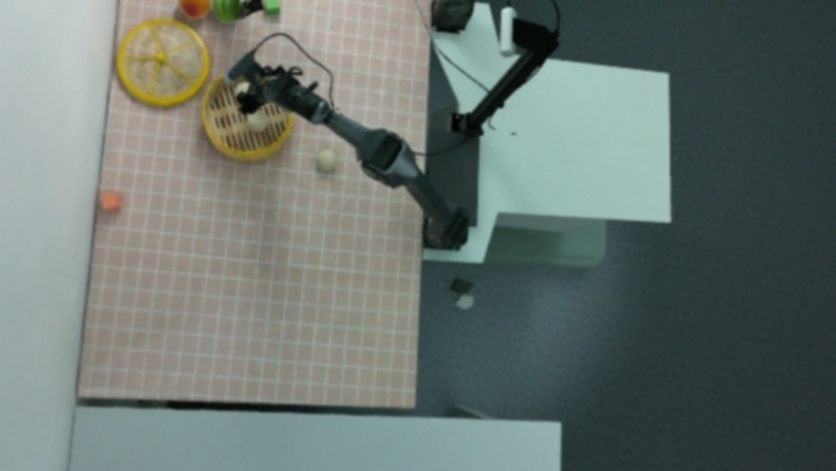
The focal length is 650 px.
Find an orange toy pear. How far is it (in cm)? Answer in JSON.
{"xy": [197, 6], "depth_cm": 158.8}
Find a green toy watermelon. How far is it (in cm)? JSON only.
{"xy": [223, 3], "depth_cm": 158.6}
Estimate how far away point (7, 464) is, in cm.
115.2
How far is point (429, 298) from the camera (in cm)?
241.2
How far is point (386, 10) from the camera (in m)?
1.726
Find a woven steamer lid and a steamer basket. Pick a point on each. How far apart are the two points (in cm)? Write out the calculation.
Woven steamer lid: at (169, 54), depth ≈ 159.4 cm
Steamer basket: at (208, 98), depth ≈ 159.9 cm
Offset across the image ≈ 14.5 cm
Depth offset = 159.9 − 159.4 = 0.5 cm
Straight-line distance = √(offset across the image² + depth offset²) = √(14.5² + 0.5²) = 14.5 cm
